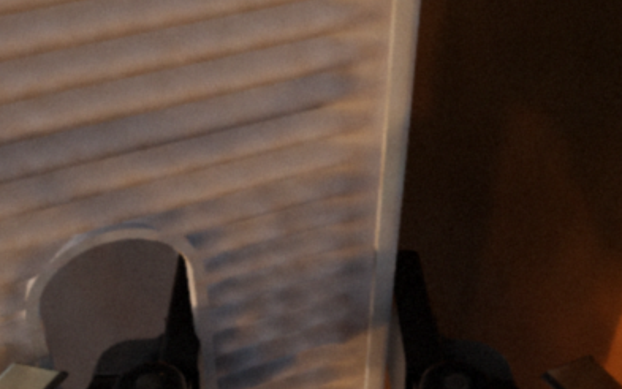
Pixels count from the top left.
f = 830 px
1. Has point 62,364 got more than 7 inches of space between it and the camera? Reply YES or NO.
YES
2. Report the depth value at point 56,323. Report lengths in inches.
14.2 inches
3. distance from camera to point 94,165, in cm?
11.9 centimeters
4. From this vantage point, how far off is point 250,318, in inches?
5.9 inches
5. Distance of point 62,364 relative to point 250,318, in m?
0.220 meters
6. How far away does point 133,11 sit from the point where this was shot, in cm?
10.5 centimeters
